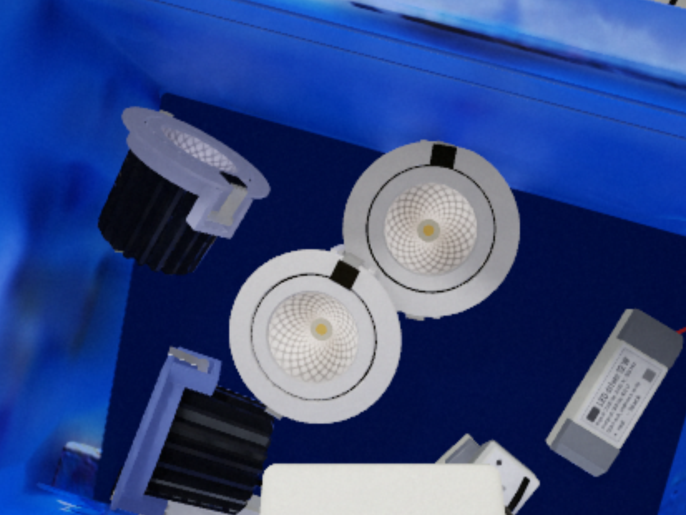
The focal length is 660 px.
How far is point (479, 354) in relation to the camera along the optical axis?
0.391 meters

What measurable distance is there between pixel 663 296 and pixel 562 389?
80 millimetres

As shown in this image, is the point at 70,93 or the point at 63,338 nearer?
the point at 70,93

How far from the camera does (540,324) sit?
389 mm

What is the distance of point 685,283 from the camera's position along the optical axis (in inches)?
15.12

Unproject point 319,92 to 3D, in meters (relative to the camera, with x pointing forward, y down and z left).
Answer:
(0.300, -0.076, 0.010)

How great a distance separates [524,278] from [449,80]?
18.7cm

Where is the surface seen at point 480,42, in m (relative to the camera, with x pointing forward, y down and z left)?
(0.194, -0.064, -0.041)

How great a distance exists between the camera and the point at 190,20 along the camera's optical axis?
0.251 metres

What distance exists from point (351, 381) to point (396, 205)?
0.299 ft

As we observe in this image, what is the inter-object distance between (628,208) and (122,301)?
0.983ft

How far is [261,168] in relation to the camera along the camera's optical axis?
1.321ft

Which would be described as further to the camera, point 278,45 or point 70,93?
point 70,93

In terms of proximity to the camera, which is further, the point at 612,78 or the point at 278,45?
the point at 278,45

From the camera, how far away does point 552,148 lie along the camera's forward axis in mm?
282

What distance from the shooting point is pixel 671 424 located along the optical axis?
38.2cm

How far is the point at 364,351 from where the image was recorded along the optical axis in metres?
0.321

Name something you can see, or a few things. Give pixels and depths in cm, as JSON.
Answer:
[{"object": "led light", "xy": [406, 206], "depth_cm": 33.9}]
